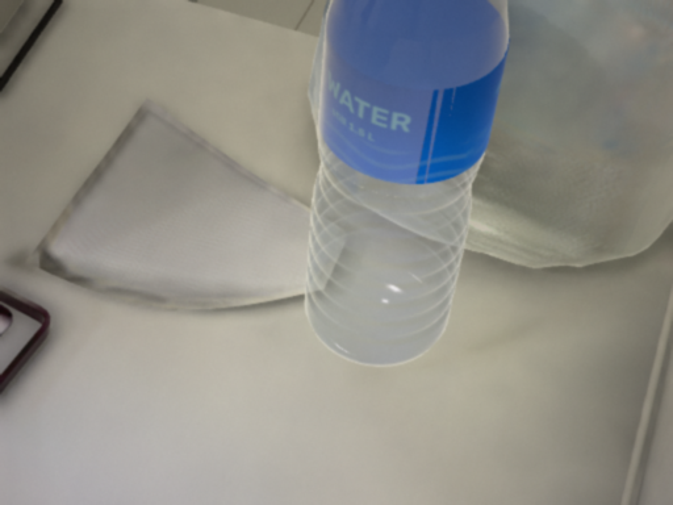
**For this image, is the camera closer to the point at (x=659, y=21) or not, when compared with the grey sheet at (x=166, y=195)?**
yes

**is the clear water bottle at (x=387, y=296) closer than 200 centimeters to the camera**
yes

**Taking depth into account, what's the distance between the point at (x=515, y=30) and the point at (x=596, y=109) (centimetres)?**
6.0 centimeters

